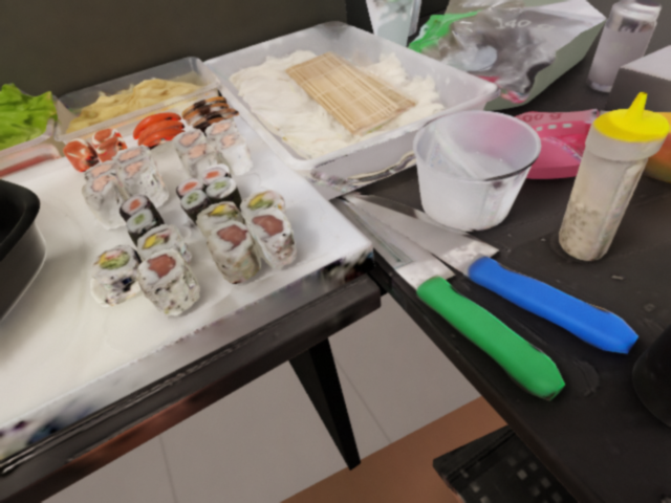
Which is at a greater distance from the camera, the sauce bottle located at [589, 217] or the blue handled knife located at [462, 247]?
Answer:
blue handled knife
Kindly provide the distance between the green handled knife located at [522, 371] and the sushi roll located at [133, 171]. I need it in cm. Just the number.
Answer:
43.1
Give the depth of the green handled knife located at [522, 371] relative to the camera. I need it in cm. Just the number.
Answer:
30.7
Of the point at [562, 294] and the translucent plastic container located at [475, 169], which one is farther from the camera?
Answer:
translucent plastic container located at [475, 169]
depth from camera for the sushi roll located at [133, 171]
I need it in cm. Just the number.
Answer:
44.2
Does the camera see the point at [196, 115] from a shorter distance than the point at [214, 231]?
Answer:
No.
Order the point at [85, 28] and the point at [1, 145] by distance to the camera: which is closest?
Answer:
point at [1, 145]
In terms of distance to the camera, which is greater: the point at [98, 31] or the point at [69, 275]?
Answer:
point at [98, 31]
